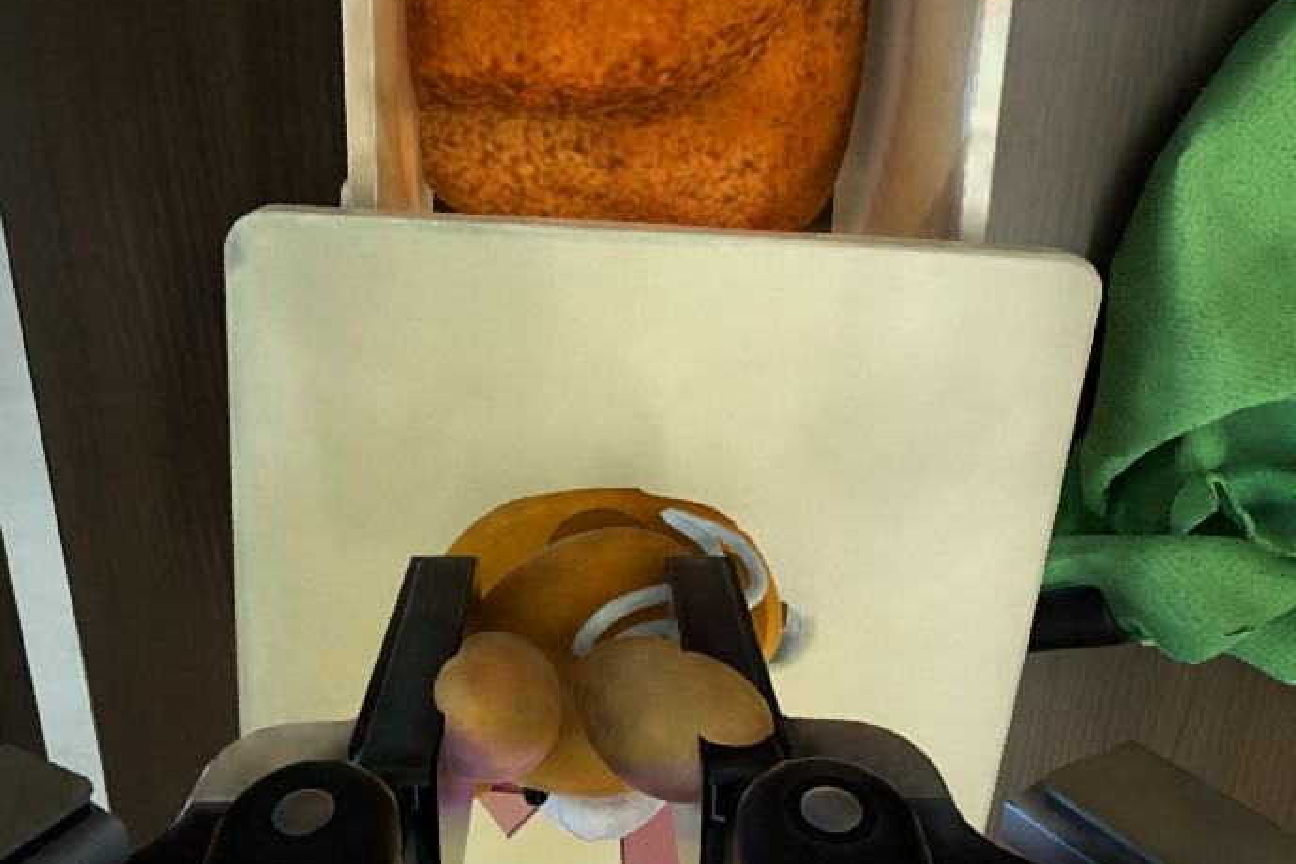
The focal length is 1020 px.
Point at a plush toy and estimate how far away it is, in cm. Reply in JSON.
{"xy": [571, 652], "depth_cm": 10.4}
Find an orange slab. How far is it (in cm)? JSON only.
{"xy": [709, 80], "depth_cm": 21.7}
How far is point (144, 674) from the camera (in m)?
0.322
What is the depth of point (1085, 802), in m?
0.063
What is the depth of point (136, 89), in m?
0.266
